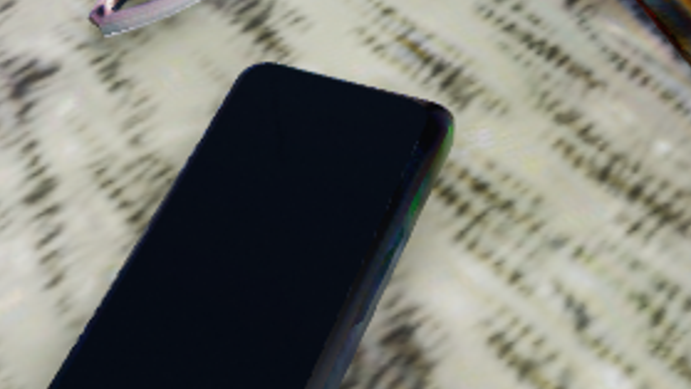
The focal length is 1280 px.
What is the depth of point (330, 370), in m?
0.335
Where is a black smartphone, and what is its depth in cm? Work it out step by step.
Position in the image: (241, 258)
Edges: (149, 223), (365, 331)
Size in the image = √((365 - 149)² + (331 - 223)²) = 241 px
Actual size ≈ 7.0 cm
Depth = focal length · actual size / size in the image = 1280 · 7.0 / 241 = 37.2 cm
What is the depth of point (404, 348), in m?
0.355
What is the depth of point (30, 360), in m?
0.349
